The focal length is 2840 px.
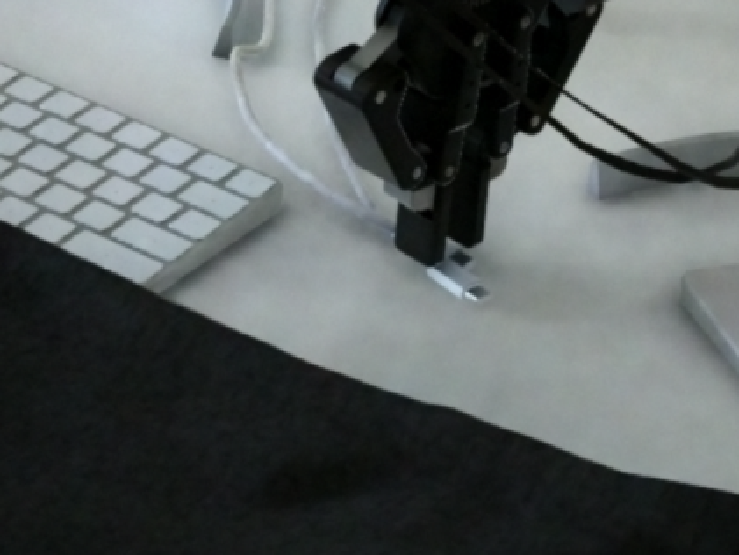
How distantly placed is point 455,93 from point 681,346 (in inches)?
5.22

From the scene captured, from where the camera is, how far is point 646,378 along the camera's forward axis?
1058 millimetres

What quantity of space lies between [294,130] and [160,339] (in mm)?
233

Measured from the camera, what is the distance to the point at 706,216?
116.0cm

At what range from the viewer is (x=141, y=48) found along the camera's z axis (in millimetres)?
1244

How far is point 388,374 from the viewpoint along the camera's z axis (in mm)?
1046

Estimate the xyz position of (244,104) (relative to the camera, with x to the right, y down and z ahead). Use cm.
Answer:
(-5.1, -7.1, 116.2)

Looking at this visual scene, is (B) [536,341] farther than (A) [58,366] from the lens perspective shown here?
Yes

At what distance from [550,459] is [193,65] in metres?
0.369

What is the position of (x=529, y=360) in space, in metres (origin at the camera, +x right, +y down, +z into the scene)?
(0.060, 0.031, 1.061)

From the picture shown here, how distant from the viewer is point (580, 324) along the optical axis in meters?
1.085

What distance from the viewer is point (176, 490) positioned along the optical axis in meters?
0.921

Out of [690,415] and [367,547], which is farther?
[690,415]

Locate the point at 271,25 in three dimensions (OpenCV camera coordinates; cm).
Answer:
(-4.4, -11.2, 126.2)

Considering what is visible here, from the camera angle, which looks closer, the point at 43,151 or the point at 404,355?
the point at 404,355

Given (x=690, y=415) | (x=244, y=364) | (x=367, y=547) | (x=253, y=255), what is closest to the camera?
(x=367, y=547)

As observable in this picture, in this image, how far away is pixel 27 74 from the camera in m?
1.192

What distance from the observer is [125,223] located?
110.4 centimetres

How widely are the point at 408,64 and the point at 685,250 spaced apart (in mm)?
162

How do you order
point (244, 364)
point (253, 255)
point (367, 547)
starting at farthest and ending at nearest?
point (253, 255)
point (244, 364)
point (367, 547)

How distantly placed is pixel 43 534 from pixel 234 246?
0.801 feet

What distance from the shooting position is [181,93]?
1213mm

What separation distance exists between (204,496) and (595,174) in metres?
0.303
